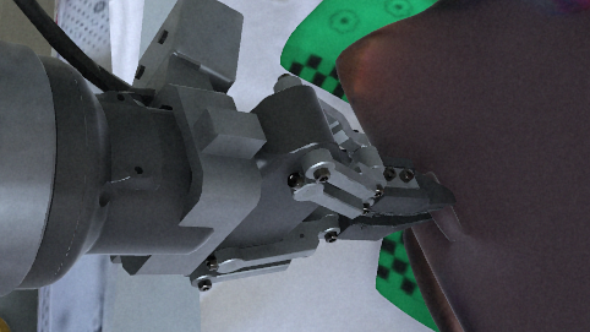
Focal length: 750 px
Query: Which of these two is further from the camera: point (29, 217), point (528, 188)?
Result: Point (528, 188) is more distant.
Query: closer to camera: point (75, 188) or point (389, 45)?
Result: Going with point (75, 188).
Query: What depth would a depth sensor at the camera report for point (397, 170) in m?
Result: Around 0.309 metres.
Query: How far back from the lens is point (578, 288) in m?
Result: Around 0.334 metres.
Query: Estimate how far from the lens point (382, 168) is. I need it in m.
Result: It's 0.284 metres away.
